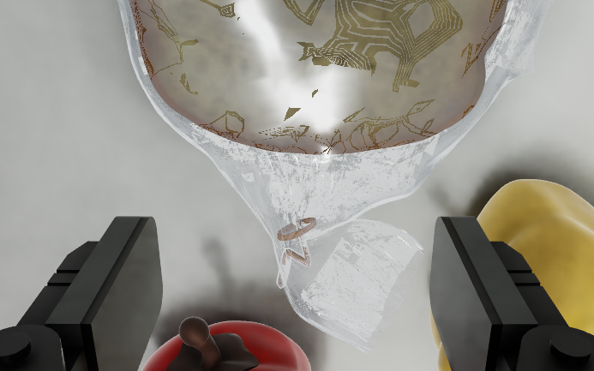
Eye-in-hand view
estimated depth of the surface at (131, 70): 20.0 centimeters.
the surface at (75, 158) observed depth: 21.3 centimeters.
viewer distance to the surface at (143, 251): 11.4 centimeters.
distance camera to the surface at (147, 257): 11.6 centimeters.
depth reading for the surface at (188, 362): 21.3 centimeters.
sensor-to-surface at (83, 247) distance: 11.5 centimeters.
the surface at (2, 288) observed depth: 23.5 centimeters.
